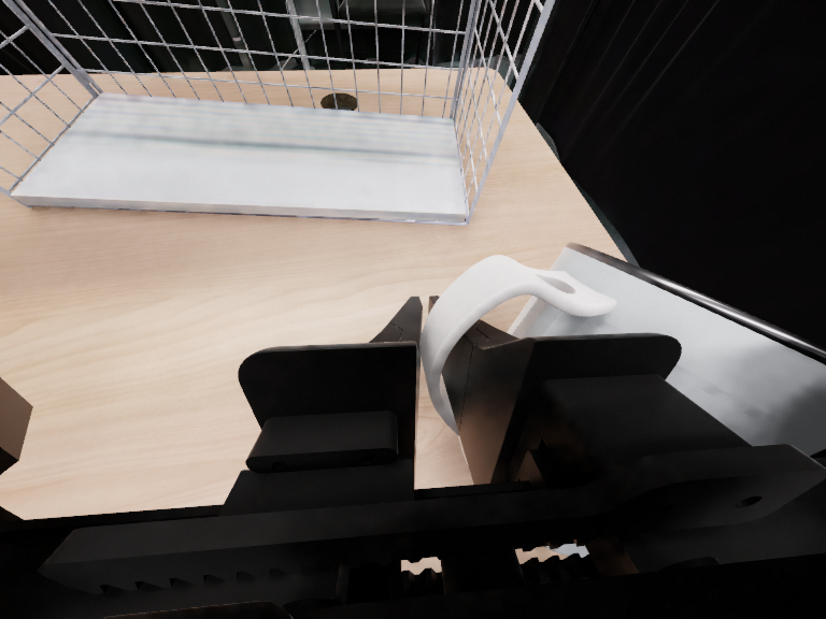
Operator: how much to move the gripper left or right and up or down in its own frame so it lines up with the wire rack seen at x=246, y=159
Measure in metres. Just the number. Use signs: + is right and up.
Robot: -0.155, 0.068
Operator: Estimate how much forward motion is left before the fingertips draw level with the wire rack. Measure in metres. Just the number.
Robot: 0.191
